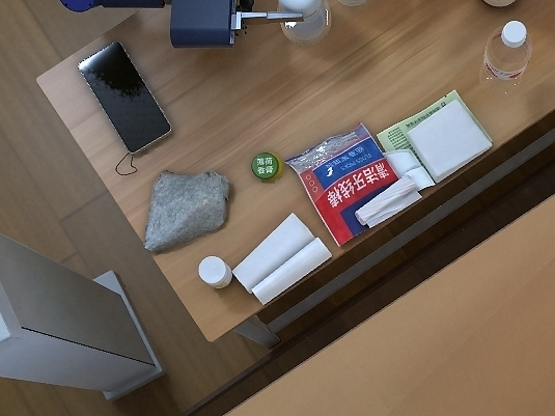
The picture puts the white tissue pack at <465, 141> at a depth of 6 feet.
The range from the camera to the grey cloth at <200, 203> is 6 feet.
Measured from the camera, the black phone at <113, 67> is 6 feet away.
